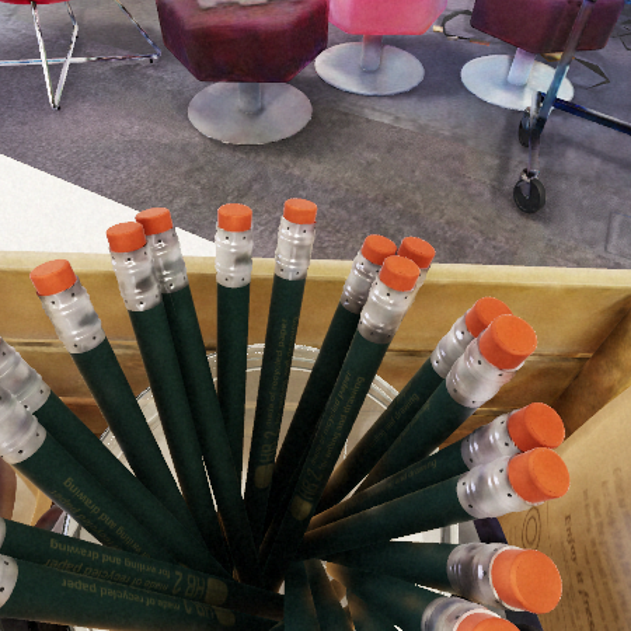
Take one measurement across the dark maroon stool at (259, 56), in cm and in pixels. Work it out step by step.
Physical size ≈ 43.4 cm
Opposite edges: (175, 56), (316, 56)
Size in pixels = 316 − 175 = 141 px
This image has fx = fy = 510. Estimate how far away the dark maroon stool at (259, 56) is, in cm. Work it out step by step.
Depth = focal length × physical size / size in pixels = 510 × 43.4 / 141 = 157.0 cm
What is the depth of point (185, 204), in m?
1.511
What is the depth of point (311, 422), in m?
0.130
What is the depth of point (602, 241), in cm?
147.3
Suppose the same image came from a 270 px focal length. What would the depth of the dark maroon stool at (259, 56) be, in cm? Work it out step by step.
Depth = focal length × physical size / size in pixels = 270 × 43.4 / 141 = 83.1 cm
